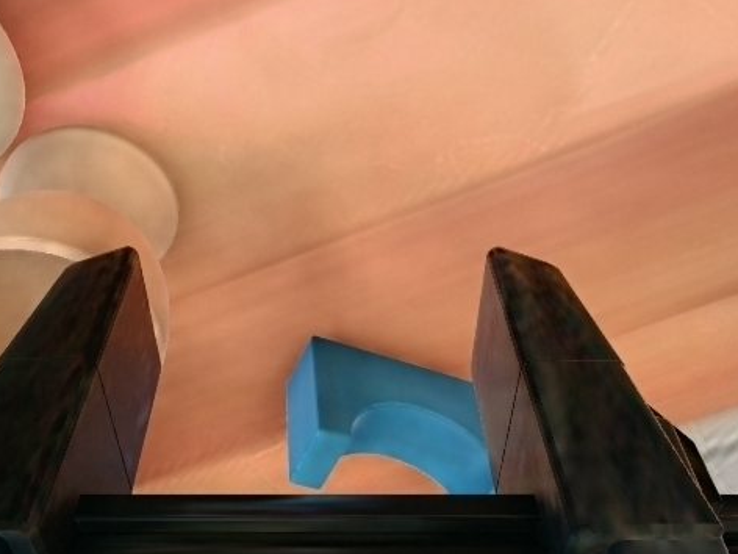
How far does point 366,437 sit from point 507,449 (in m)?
0.105

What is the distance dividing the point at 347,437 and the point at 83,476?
0.099m

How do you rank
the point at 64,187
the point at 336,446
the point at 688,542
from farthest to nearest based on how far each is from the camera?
the point at 336,446
the point at 64,187
the point at 688,542

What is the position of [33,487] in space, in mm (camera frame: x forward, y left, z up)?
(76, 34, -21)

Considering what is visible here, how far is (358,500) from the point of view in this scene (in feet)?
0.283

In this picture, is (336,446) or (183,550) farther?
(336,446)

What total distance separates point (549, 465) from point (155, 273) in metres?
0.086

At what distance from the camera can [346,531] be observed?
0.284 ft

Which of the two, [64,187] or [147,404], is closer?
[147,404]

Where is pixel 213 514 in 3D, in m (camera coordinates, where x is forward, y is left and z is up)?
(0.084, 0.017, -0.026)

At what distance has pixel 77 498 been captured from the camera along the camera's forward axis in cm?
8.5

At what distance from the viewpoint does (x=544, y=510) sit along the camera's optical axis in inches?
3.29

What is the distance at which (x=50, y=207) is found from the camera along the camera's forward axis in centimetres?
13.2

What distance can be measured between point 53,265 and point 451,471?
116 millimetres

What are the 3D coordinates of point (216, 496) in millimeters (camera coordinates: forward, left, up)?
(86, 17, -25)

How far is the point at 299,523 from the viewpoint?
0.086 m

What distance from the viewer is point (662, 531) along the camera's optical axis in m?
0.074

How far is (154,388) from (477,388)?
0.051m

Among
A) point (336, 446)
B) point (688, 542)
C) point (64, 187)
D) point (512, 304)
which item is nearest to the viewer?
point (688, 542)

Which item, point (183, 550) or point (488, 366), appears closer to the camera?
point (183, 550)

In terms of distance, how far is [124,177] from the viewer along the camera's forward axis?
16.2cm

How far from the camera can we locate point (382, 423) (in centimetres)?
20.1
